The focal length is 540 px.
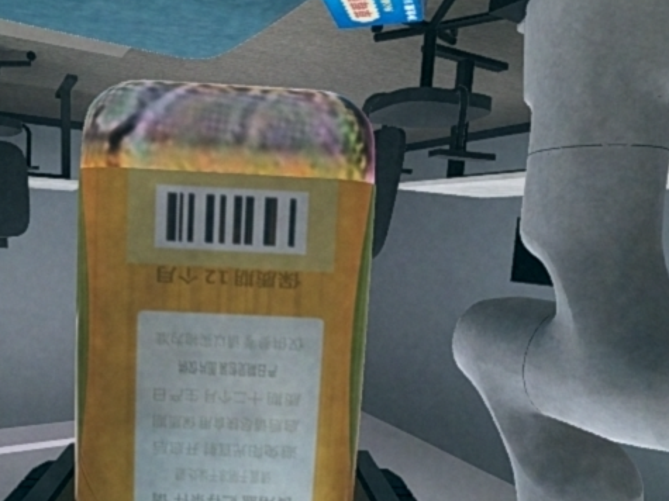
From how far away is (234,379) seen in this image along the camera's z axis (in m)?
0.096

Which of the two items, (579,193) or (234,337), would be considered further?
(579,193)

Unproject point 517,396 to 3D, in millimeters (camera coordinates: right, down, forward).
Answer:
(173, 142, 538)

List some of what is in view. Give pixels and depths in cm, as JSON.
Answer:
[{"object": "yellow tea bottle", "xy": [254, 246], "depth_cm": 9.6}]

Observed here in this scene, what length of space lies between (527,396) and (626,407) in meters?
0.097

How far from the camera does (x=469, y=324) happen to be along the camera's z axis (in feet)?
1.959

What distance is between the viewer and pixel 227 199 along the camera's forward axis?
0.311 feet

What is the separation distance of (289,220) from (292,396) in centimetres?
3.2

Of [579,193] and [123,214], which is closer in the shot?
[123,214]

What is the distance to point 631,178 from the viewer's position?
48.7cm

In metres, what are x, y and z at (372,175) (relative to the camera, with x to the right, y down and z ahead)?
(0.006, -0.014, 0.106)

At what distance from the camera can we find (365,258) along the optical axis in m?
0.103

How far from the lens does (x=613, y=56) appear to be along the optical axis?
0.485 m

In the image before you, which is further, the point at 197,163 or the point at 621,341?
the point at 621,341

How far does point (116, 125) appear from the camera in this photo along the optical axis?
92 millimetres

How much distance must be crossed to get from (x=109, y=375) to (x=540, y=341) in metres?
0.480

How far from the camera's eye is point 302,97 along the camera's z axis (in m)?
0.100

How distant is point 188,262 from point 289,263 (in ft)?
0.060
